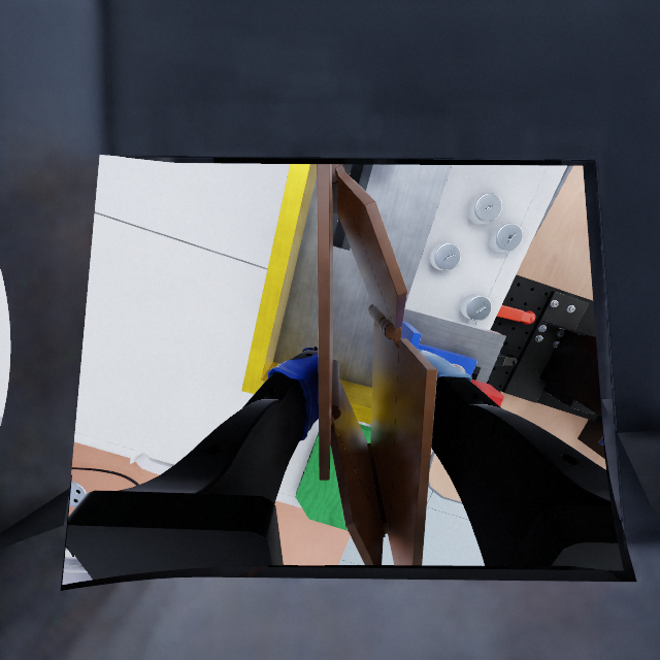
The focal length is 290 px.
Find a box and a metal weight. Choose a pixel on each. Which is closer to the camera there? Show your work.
Box: at (394, 458), depth ≈ 11.8 cm
Metal weight: at (480, 303), depth ≈ 27.7 cm
Comparison: 11.8 < 27.7
Answer: box
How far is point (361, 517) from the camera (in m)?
0.104
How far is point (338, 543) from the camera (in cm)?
63.8
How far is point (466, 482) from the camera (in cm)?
8.6
